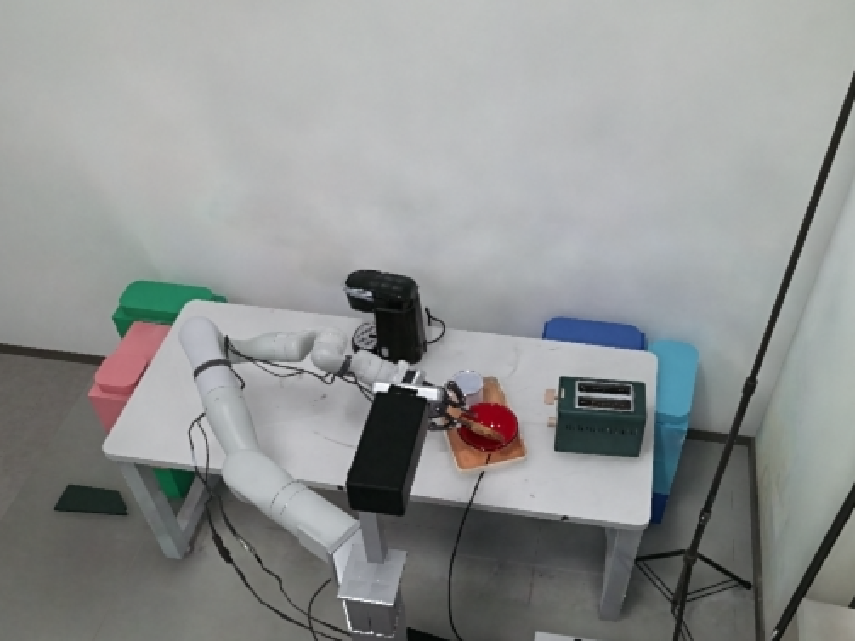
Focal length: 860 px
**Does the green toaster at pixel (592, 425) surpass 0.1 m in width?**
Yes.

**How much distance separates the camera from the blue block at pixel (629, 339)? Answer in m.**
It's roughly 2.54 m from the lens.

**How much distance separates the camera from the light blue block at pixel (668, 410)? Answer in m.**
It's about 2.36 m away.

